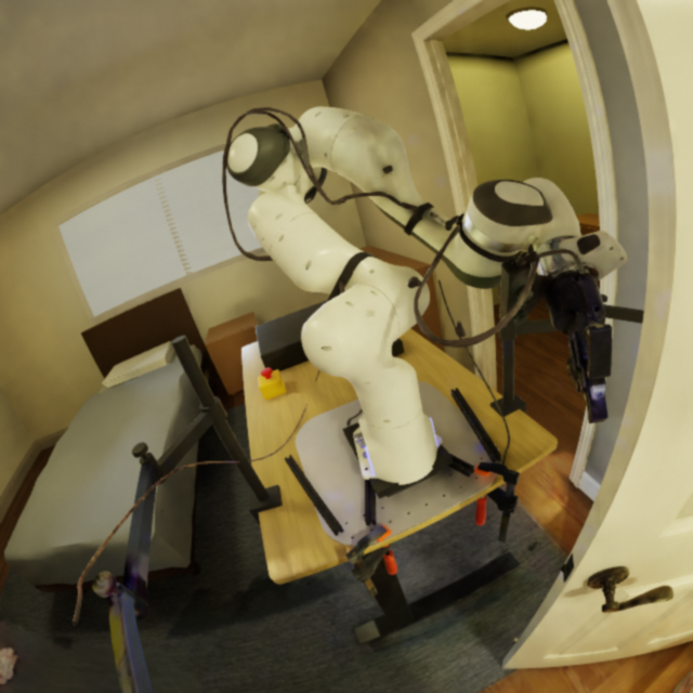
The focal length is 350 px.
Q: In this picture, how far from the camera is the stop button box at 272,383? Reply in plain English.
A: In camera coordinates, the stop button box at 272,383 has a depth of 111.5 cm.
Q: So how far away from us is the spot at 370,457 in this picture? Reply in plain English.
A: The spot at 370,457 is at a depth of 64.3 cm.
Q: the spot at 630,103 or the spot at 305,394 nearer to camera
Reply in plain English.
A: In the depth comparison of the spot at 630,103 and the spot at 305,394, the closer one is the spot at 630,103.
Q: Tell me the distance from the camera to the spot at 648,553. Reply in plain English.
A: The camera sees the spot at 648,553 at a depth of 26.4 cm.
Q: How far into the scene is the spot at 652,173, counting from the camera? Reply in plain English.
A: The photo places the spot at 652,173 at a depth of 13.7 cm.
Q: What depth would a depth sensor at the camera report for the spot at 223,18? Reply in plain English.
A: Relative to the camera, the spot at 223,18 sits at a depth of 103.5 cm.
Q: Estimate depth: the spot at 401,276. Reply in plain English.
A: The spot at 401,276 appears at a camera distance of 54.0 cm.
